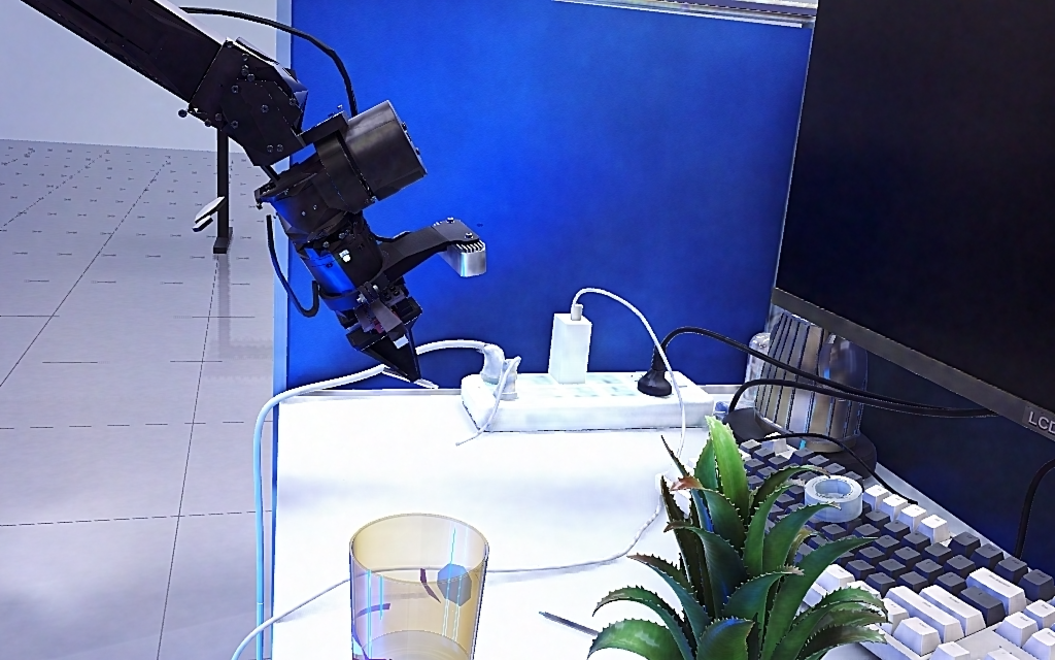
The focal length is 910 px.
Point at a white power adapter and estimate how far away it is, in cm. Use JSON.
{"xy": [565, 333], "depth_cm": 97.9}
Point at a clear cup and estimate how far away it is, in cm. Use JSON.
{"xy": [418, 585], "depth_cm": 48.6}
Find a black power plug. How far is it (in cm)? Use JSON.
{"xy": [656, 376], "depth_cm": 97.8}
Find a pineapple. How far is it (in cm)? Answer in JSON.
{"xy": [745, 575], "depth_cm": 29.5}
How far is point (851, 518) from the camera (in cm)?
69.7
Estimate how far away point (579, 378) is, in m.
0.998
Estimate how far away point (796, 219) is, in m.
0.804
